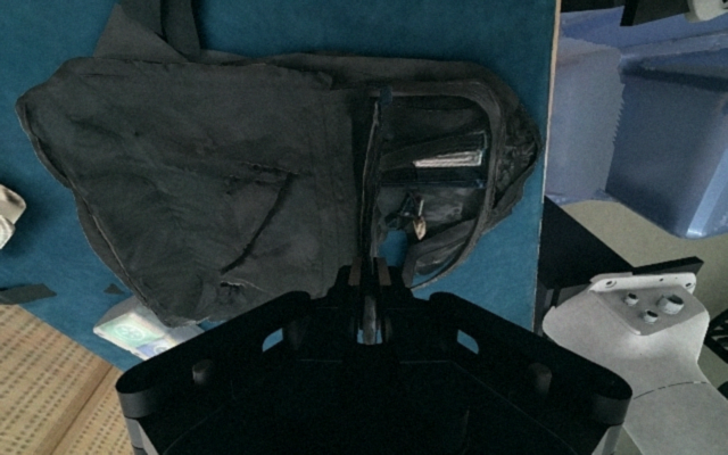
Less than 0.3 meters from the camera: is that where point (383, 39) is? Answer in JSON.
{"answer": true}
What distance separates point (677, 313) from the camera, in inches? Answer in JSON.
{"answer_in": 15.2}
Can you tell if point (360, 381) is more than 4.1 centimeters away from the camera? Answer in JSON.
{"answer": true}
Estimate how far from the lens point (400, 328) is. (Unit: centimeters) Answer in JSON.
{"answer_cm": 8.1}
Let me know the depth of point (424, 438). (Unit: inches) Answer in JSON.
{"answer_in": 2.1}
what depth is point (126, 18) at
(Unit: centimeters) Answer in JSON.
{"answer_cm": 21.6}
